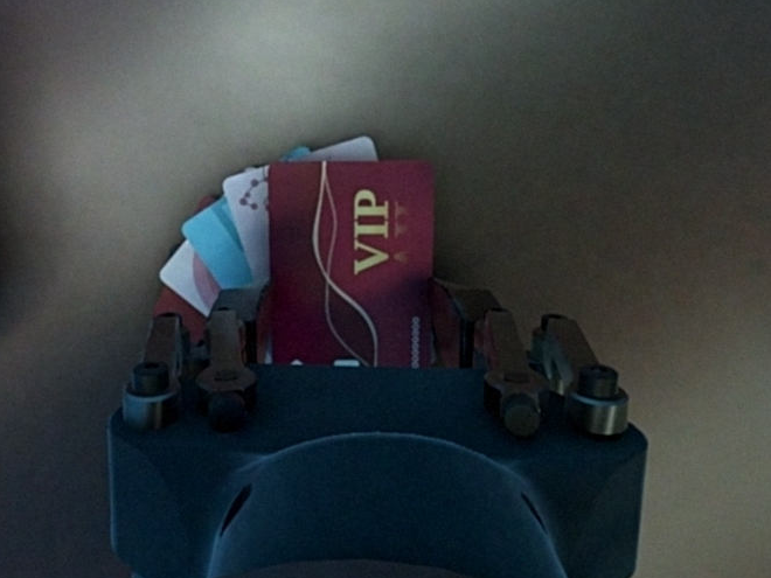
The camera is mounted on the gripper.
Wrist camera up/down from the gripper axis toward the cyan card at [221, 230]: Up.
approach-axis distance from the jaw tips to the cyan card at [221, 230]: 15 millimeters.
sideways offset of the cyan card at [221, 230] from fingertips: Left: 45 millimeters.
